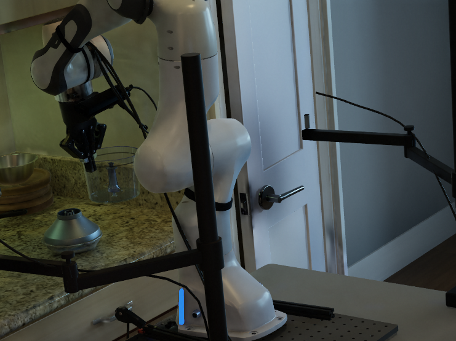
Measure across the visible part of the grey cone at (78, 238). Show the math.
Real size ≈ 10.8 cm
Edges: (53, 222), (93, 248)
Size in the image = √((93 - 53)² + (248 - 222)²) = 48 px
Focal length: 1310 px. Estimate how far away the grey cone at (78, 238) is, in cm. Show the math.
Depth = focal length · real size / size in the image = 1310 · 10.8 / 48 = 294.8 cm
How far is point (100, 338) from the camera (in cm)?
284.0
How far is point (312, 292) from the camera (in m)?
2.73
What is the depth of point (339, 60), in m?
4.65
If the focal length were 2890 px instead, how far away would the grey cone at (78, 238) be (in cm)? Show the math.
Depth = focal length · real size / size in the image = 2890 · 10.8 / 48 = 650.3 cm
